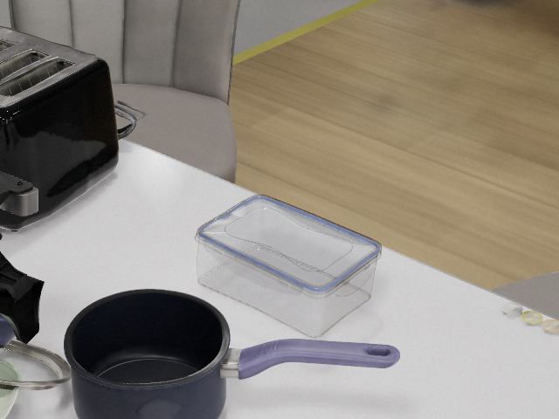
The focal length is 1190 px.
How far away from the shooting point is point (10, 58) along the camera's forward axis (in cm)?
157.0

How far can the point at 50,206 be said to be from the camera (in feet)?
5.017

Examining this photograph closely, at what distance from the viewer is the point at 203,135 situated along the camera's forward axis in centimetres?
235.8

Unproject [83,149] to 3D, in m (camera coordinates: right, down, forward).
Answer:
(-0.259, -0.079, 1.566)

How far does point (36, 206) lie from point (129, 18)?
1463mm

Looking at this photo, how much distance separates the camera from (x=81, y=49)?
2.530 metres

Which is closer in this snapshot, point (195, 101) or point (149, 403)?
point (149, 403)

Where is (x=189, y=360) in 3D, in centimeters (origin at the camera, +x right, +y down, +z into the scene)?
(-9.7, 16.2, 127.2)

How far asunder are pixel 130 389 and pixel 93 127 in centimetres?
54.6

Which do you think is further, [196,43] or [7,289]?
[196,43]

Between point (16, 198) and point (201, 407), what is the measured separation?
270 mm

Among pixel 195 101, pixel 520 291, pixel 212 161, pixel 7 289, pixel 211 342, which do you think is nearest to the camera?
pixel 7 289

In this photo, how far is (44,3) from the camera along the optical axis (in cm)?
244.6

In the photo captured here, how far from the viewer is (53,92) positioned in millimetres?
1495

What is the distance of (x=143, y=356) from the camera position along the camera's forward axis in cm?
127.8

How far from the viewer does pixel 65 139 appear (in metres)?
1.523

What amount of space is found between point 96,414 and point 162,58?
4.945 ft
